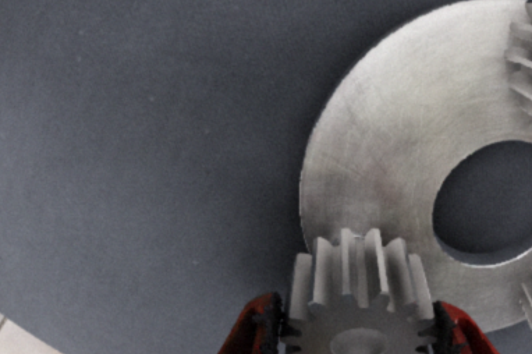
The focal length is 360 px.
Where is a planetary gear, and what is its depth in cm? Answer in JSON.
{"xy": [336, 315], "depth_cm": 8.3}
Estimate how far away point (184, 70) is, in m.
0.097
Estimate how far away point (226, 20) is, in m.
0.088
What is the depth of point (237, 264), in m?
0.139
